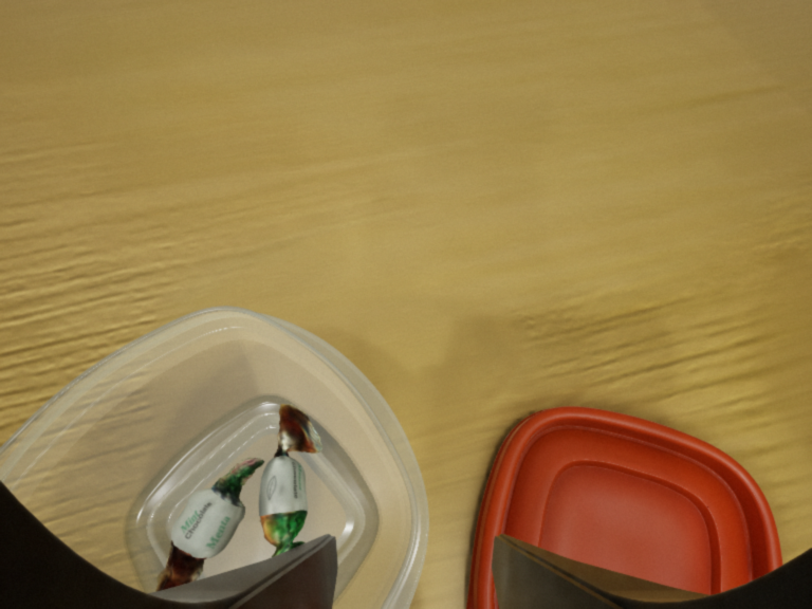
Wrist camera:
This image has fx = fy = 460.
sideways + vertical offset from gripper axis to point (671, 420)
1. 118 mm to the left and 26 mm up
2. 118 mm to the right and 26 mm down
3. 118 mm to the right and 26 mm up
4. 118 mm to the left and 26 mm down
2
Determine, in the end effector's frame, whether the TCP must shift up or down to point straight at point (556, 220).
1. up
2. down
1
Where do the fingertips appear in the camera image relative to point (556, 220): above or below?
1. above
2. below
2
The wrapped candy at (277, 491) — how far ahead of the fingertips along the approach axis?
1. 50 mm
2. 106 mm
1
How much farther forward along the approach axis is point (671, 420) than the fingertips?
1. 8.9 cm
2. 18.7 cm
1
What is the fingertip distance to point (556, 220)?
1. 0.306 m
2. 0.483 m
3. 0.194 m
3
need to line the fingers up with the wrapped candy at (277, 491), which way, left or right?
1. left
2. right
1
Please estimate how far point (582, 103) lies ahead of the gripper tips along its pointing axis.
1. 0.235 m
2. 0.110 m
1
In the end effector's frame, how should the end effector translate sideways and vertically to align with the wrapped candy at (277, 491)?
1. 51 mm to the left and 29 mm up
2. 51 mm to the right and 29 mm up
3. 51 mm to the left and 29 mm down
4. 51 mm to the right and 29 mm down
3
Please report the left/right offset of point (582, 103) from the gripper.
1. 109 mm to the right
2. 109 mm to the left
1
